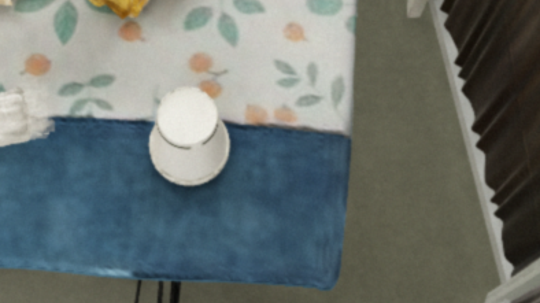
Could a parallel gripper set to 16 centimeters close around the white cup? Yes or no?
Yes.
